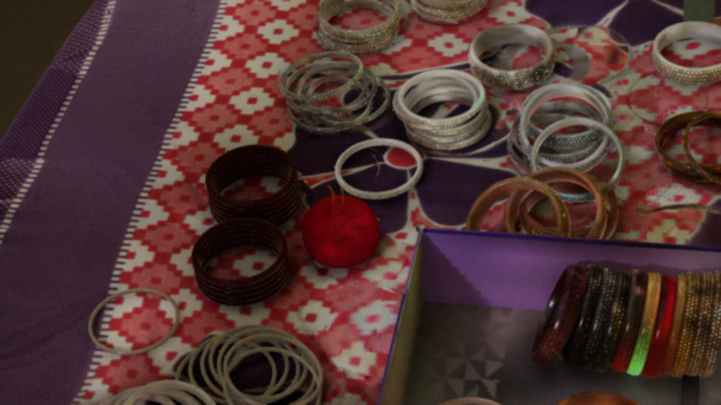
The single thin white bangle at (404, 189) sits 4.3 ft from the camera.
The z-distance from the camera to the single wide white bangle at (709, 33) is 4.6 ft.
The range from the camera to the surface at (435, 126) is 4.4 ft.
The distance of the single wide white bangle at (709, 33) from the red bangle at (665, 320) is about 1.2 ft.
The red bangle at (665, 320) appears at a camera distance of 3.6 ft.
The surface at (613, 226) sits 4.1 ft from the camera.
